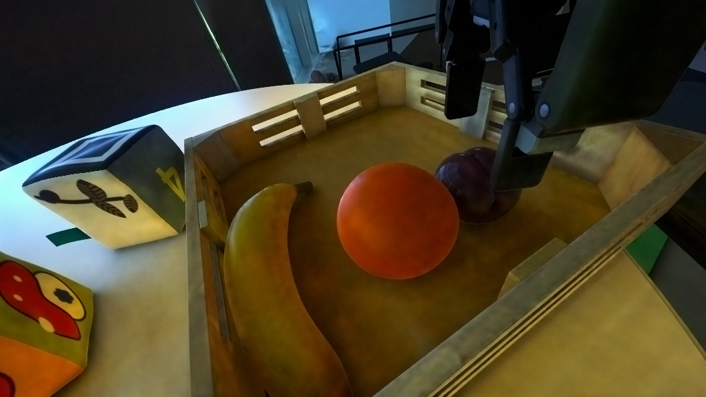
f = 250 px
the round orange toy at pixel (387,213) depth: 4.8 in.
the spot at (591,304) depth value: 5.4 in.
distance the spot at (276,92) to the round orange toy at pixel (387,213): 19.2 in.
how much farther the spot at (179,191) is than the spot at (413,219): 5.0 in.
closest between the spot at (480,371) and the spot at (143,279): The spot at (480,371).
